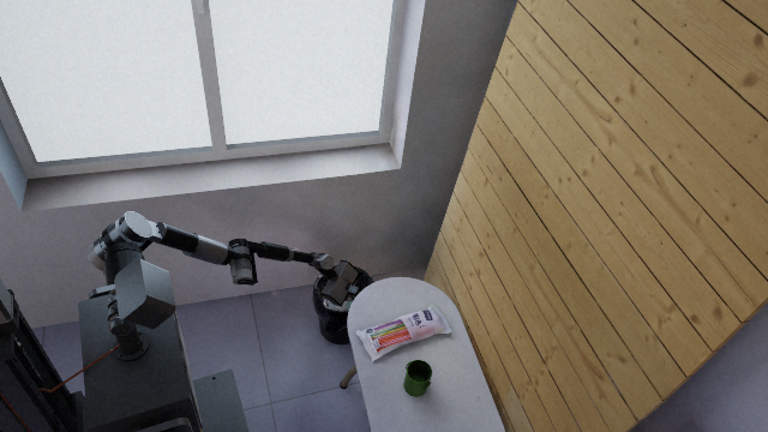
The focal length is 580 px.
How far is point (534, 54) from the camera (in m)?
1.476
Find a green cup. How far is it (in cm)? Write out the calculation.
Pixel: (415, 384)
Edge pixels: (415, 396), (420, 360)
Size in pixels = sqrt((420 - 415)**2 + (396 - 360)**2) = 36 px
True size ~ 11.2 cm
Distance from the camera = focal length * true size / size in pixels = 580 * 11.2 / 36 = 180.4 cm
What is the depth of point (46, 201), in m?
1.929
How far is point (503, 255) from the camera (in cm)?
173.7
